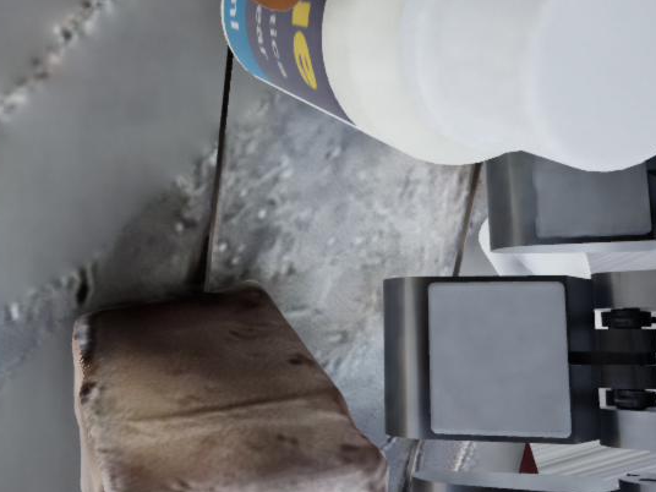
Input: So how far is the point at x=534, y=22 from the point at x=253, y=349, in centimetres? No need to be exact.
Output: 15 cm.
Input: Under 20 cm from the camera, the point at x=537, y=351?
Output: Yes.
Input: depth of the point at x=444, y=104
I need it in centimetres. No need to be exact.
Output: 11 cm.
